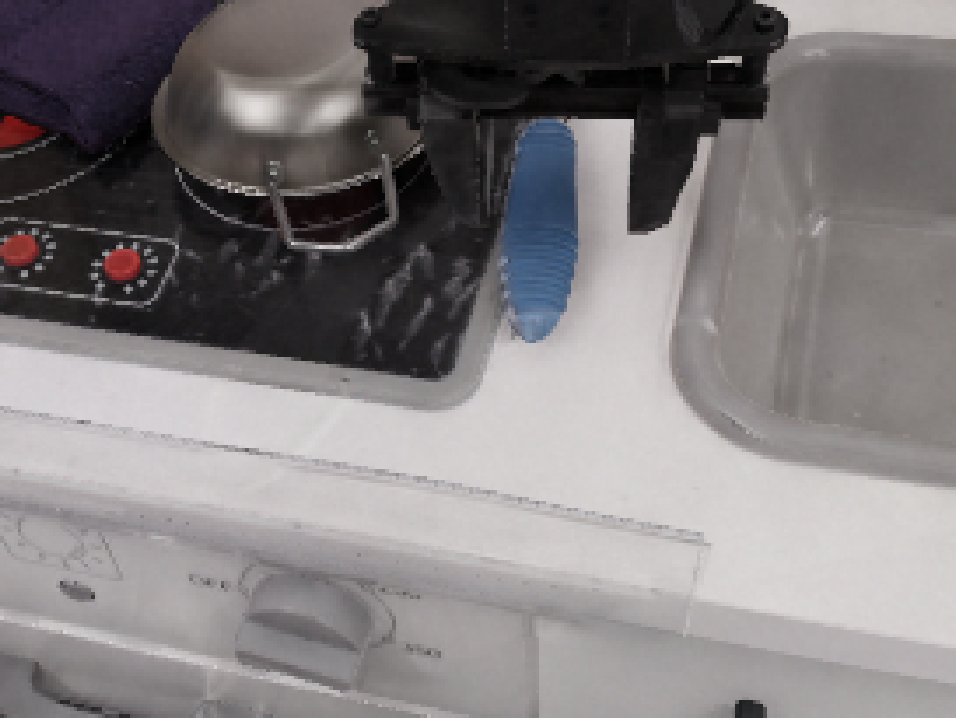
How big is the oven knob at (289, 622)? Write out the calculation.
True size ≈ 3.8 cm
Opposite edges: (245, 608), (364, 648)
Size in the image = sqrt((364 - 245)^2 + (648 - 608)^2) = 126 px
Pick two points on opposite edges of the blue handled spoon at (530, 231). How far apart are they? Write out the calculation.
True size ≈ 2.3 cm
Opposite edges: (501, 231), (577, 231)
Size in the image = 577 - 501 = 76 px
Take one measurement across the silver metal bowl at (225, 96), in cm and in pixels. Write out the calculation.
True size ≈ 8.1 cm
Opposite edges: (182, 46), (409, 160)
Size in the image = sqrt((409 - 182)^2 + (160 - 46)^2) = 254 px
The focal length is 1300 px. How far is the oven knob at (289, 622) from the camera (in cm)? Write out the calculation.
Depth = focal length * true size / size in the image = 1300 * 3.8 / 126 = 39.2 cm
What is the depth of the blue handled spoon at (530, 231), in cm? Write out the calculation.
Depth = focal length * true size / size in the image = 1300 * 2.3 / 76 = 39.3 cm
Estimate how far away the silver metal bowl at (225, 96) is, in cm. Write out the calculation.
Depth = focal length * true size / size in the image = 1300 * 8.1 / 254 = 41.5 cm
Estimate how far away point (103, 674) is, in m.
0.501
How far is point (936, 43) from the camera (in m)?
0.431
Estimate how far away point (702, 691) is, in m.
0.385
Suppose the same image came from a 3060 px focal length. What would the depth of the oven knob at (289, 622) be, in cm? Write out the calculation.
Depth = focal length * true size / size in the image = 3060 * 3.8 / 126 = 92.3 cm
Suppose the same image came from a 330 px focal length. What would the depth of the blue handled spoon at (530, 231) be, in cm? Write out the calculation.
Depth = focal length * true size / size in the image = 330 * 2.3 / 76 = 10.0 cm
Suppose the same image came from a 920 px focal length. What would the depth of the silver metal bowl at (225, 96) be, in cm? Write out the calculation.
Depth = focal length * true size / size in the image = 920 * 8.1 / 254 = 29.3 cm
